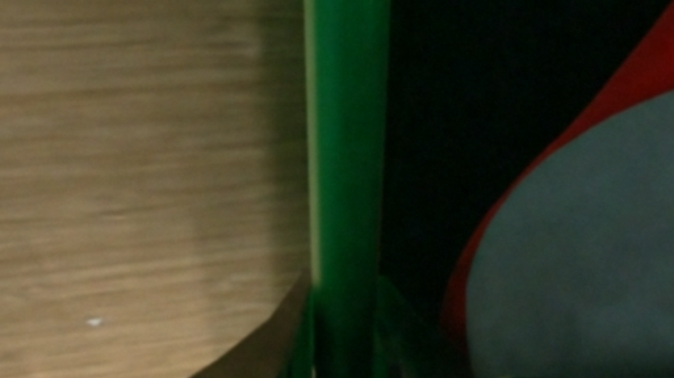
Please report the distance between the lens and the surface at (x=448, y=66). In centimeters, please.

12.9 centimeters

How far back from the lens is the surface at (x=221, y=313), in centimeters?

17.9 centimeters

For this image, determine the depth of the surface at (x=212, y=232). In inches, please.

6.5 inches

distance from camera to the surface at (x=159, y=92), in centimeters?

14.6 centimeters

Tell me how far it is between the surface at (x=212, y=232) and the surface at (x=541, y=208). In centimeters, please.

11.7 centimeters

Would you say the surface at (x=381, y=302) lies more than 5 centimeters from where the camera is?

yep

